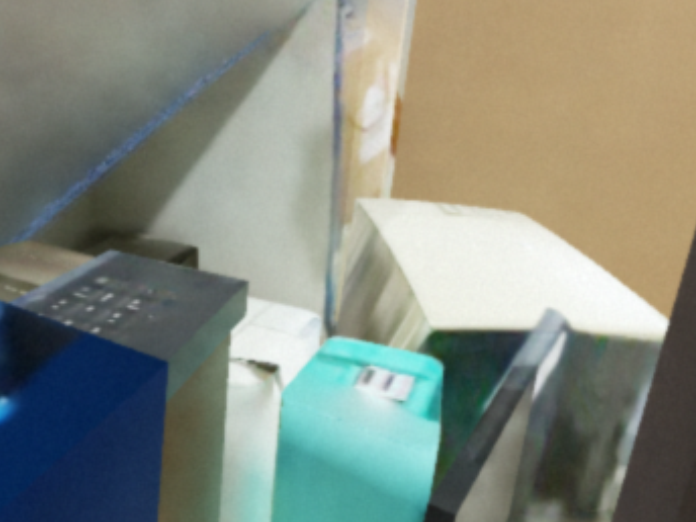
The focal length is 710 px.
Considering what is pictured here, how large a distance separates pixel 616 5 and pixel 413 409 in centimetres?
93.7

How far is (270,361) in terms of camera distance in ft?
2.076

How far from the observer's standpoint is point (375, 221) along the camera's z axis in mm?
886

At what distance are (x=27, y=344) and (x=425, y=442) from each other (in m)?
0.297

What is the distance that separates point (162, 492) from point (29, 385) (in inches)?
6.64

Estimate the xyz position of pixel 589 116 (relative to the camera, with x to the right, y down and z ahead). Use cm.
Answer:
(42.2, -25.5, 125.5)

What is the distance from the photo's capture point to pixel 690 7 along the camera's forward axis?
45.55 inches

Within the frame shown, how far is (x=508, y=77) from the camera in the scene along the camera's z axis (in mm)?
1276

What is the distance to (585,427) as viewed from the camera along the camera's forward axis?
74.1 centimetres

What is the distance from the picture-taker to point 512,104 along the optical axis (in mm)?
1288

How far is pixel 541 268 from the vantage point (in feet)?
2.667

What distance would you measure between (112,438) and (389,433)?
273mm

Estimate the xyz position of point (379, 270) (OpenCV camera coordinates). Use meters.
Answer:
(0.035, 0.010, 0.832)

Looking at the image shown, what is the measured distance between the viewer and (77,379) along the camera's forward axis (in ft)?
0.866
